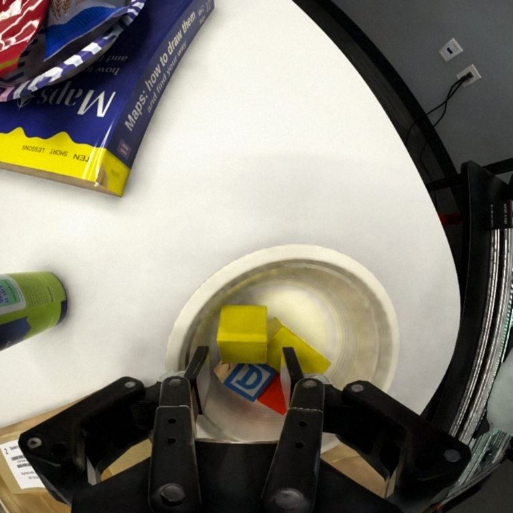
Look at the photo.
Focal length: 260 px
**Question:** Along the tool's pointing axis, how far past the tip is the surface at (x=379, y=345) in centimetres? Reply in plain English.
**Answer:** Close to 2.2 cm.

**Question:** What's the distance from the claw tips to the surface at (x=454, y=404) in centimetres? Reply in plain English.
**Answer:** About 33.1 cm.

**Question:** Please estimate how far the surface at (x=505, y=259) lies ahead of the gripper tips along its pointing axis. Report lengths in centimetres. Reply in plain English.
**Answer:** 8.4 cm in the pointing direction.

